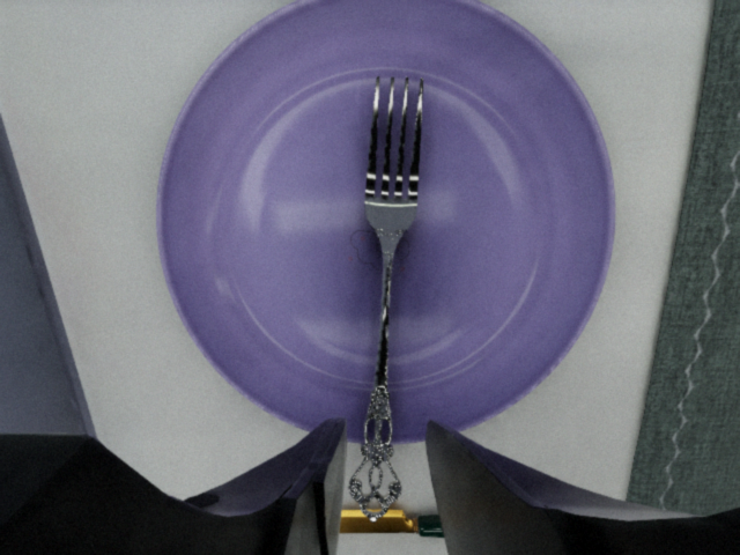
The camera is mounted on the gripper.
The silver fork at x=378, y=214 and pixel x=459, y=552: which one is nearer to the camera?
Pixel x=459, y=552.
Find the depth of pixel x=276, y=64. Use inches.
5.0 inches.
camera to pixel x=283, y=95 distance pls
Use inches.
5.4 inches.
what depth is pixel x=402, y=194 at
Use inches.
5.8 inches.
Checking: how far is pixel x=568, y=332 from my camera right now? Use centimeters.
13.8 centimeters.
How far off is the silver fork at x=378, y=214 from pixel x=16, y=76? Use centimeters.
19.1 centimeters.
